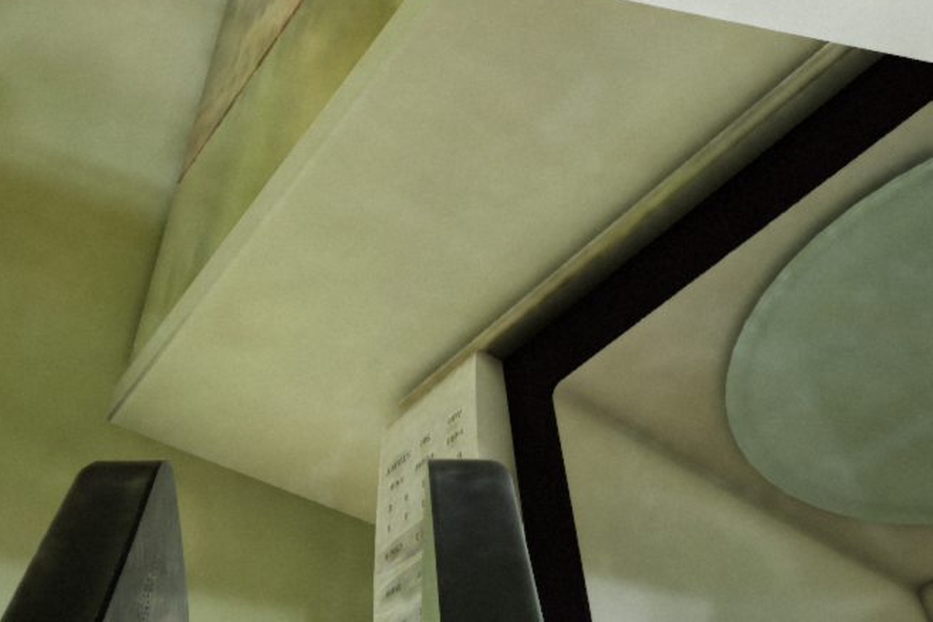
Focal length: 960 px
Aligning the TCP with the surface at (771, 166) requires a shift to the right.
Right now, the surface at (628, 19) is 41.4 cm from the gripper tips.
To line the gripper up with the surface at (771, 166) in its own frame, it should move 19.6 cm to the right and 8.5 cm down.
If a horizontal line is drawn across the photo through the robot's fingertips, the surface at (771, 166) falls above it.
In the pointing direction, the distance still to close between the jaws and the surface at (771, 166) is 38.3 cm.
